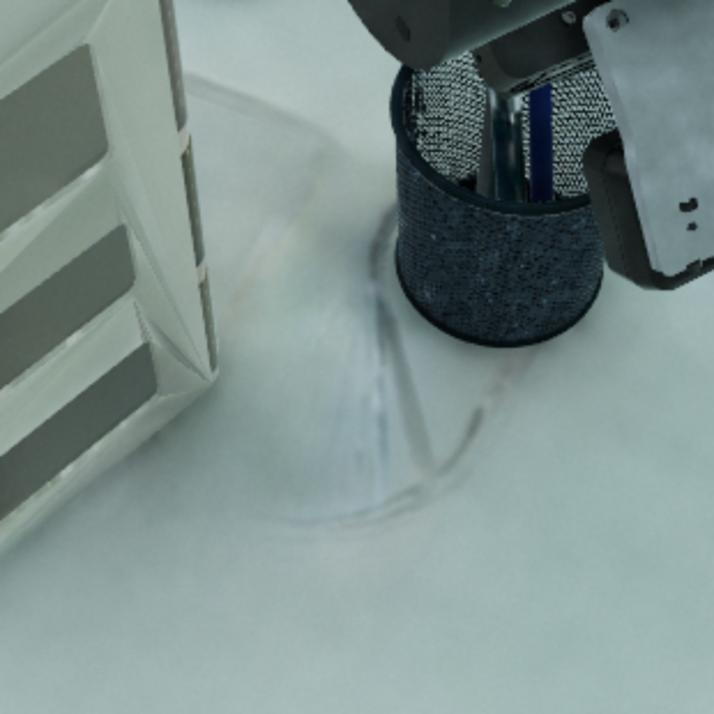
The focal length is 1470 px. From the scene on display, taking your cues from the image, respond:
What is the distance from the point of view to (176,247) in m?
0.454

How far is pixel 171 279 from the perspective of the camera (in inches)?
18.28

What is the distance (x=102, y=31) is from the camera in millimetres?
359

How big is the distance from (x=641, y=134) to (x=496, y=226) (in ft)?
0.414

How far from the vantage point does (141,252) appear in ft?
1.443

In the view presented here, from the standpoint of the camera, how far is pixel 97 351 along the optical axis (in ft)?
1.504

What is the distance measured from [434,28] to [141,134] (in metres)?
0.159

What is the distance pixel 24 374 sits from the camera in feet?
1.437

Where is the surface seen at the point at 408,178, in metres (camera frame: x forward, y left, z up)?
(0.491, -0.017, 0.060)

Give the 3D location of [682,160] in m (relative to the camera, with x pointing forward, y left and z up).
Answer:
(0.360, -0.080, 0.048)

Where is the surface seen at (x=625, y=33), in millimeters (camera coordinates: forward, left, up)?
(354, -65, 78)

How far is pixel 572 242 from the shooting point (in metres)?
0.491

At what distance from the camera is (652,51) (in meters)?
0.355

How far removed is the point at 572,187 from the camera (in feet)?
1.862
